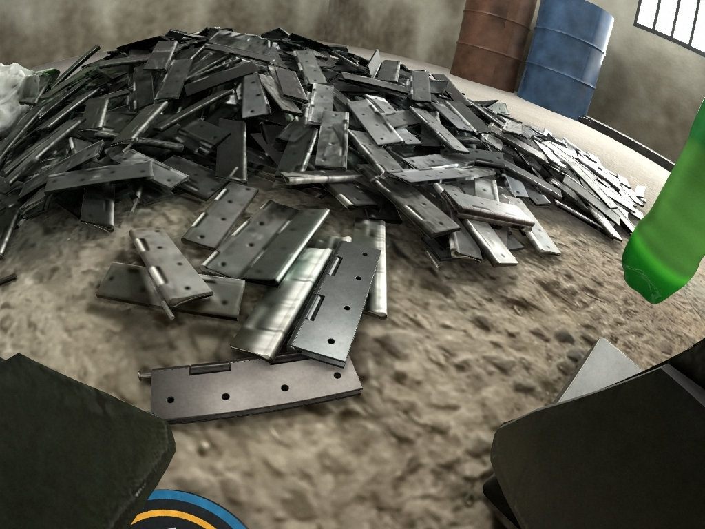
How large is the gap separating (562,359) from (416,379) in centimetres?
13.1

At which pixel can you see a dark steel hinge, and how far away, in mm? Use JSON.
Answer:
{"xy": [188, 397], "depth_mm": 170}

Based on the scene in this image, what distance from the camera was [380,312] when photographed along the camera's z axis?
24.9 cm

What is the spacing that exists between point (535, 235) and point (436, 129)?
21.7 centimetres

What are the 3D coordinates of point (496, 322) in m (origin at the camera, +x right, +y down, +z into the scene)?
(0.118, 0.047, 0.267)

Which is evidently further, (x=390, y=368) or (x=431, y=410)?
(x=390, y=368)

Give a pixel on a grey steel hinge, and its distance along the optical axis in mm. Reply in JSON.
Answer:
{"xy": [334, 338], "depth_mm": 212}

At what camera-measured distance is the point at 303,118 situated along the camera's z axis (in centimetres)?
45.7

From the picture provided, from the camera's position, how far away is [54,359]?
170 mm

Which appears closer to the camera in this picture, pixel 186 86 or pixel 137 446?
pixel 137 446

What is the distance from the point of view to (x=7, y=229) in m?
0.242

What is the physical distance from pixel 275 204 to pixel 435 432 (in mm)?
263

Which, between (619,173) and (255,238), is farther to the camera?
(619,173)

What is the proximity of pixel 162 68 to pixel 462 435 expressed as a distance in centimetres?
59.6

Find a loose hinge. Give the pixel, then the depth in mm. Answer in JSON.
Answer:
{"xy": [262, 337], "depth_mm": 209}

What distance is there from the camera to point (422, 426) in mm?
188

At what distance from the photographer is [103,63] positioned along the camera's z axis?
0.438 meters

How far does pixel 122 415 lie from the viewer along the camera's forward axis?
6.0 centimetres

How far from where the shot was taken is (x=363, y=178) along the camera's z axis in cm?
38.5

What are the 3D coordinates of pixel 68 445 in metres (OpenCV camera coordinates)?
(-0.051, 0.032, 0.042)
